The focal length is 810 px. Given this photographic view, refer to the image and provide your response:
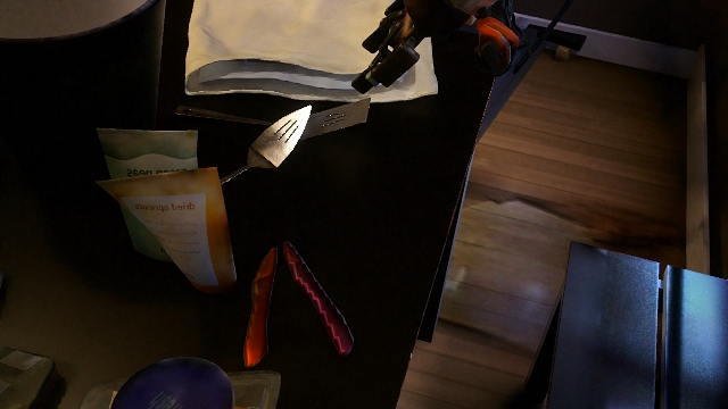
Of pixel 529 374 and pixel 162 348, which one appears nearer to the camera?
pixel 162 348

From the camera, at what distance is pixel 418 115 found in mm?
1167

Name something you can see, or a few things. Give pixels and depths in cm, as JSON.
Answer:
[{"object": "metal utensil", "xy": [360, 113], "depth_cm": 109.1}, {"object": "orange red stick", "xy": [259, 303], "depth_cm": 90.6}, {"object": "dark red stick", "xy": [340, 341], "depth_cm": 87.7}, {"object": "pie server", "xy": [269, 143], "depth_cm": 108.5}]

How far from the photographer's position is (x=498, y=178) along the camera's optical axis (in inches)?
86.59

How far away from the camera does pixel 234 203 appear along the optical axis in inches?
40.07

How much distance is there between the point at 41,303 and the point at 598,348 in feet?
2.740

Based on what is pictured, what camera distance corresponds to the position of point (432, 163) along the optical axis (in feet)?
3.599

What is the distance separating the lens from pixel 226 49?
1222 millimetres

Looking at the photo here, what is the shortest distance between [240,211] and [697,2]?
1937 mm

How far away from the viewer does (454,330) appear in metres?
1.833

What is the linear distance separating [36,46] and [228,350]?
0.364m

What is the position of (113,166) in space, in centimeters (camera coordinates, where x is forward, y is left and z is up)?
(84.9, 26.4, 4.0)

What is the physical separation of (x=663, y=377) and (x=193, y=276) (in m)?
0.775

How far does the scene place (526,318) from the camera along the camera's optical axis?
1869 millimetres

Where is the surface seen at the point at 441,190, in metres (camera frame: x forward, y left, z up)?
(1.060, -0.103, 0.019)

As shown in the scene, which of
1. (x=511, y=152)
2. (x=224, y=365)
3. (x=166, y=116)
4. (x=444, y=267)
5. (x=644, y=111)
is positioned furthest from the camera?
(x=644, y=111)

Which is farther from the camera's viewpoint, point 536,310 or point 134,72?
point 536,310

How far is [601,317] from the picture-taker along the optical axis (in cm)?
132.4
